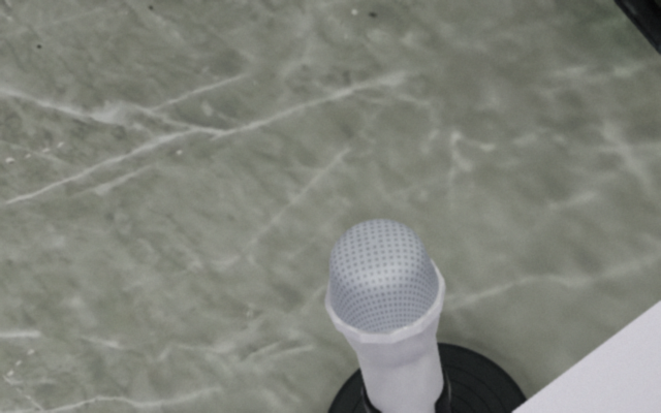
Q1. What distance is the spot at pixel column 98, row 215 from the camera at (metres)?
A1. The image puts the spot at pixel column 98, row 215 at a depth of 1.32 metres.

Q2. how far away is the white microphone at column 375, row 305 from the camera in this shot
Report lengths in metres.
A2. The camera is separated from the white microphone at column 375, row 305 by 0.98 metres.

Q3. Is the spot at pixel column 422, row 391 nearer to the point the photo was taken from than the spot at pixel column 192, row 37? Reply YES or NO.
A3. YES.

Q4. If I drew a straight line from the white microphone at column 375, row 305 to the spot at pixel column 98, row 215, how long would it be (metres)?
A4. The white microphone at column 375, row 305 and the spot at pixel column 98, row 215 sit about 0.37 metres from each other.

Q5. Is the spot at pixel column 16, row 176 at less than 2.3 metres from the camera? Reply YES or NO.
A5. YES.

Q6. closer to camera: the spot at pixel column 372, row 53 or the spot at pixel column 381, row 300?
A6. The nearer to the camera, of the spot at pixel column 372, row 53 and the spot at pixel column 381, row 300, is the spot at pixel column 381, row 300.

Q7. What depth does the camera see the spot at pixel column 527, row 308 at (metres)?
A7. The spot at pixel column 527, row 308 appears at a camera distance of 1.28 metres.

